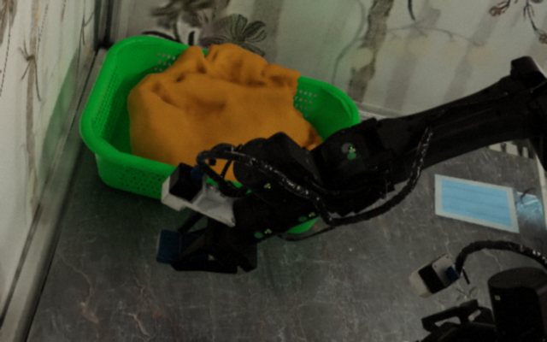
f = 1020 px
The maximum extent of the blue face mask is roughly 0.13 m.
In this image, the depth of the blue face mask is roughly 1.57 m.
